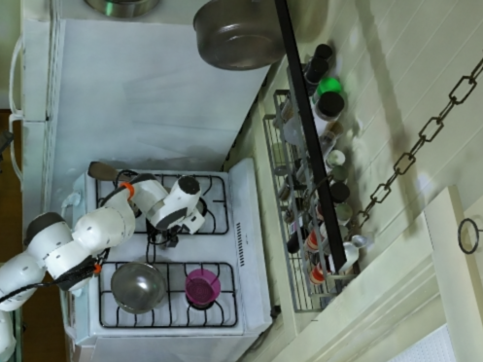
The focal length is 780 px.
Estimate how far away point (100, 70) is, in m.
2.296
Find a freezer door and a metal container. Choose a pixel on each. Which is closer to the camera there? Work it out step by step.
Freezer door: at (35, 39), depth ≈ 212.4 cm
Metal container: at (139, 291), depth ≈ 255.0 cm
Comparison: 212.4 < 255.0
Closer to the camera: freezer door
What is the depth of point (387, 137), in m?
1.743
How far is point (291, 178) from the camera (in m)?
2.126
